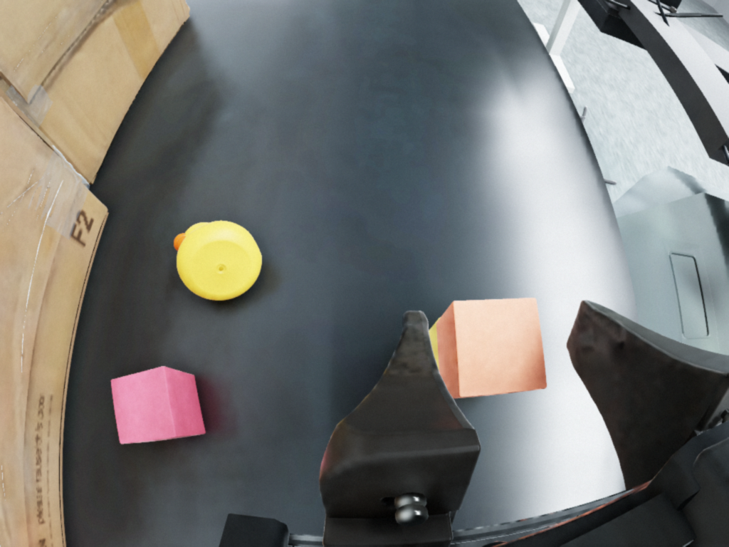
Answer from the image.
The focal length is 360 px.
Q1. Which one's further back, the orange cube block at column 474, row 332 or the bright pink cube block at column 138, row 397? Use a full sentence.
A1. Between the orange cube block at column 474, row 332 and the bright pink cube block at column 138, row 397, the object deeper in the scene is the bright pink cube block.

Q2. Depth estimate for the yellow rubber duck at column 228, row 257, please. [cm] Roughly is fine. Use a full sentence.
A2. The distance from the camera to the yellow rubber duck at column 228, row 257 is 18 centimetres.

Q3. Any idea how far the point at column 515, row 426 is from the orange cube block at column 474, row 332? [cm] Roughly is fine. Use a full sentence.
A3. A string stretched from the point at column 515, row 426 to the orange cube block at column 474, row 332 would measure 9 centimetres.

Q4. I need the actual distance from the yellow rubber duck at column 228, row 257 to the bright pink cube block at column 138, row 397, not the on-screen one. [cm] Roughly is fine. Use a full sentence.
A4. The estimated distance from the bright pink cube block at column 138, row 397 to the yellow rubber duck at column 228, row 257 is 9 centimetres.

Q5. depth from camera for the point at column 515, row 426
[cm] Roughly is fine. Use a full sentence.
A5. Along the camera's viewing axis, the point at column 515, row 426 is 17 centimetres out.

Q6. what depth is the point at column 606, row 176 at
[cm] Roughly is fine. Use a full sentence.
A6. The distance between the lens and the point at column 606, row 176 is 114 centimetres.

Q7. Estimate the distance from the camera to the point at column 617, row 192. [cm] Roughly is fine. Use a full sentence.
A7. The z-distance from the camera to the point at column 617, row 192 is 111 centimetres.

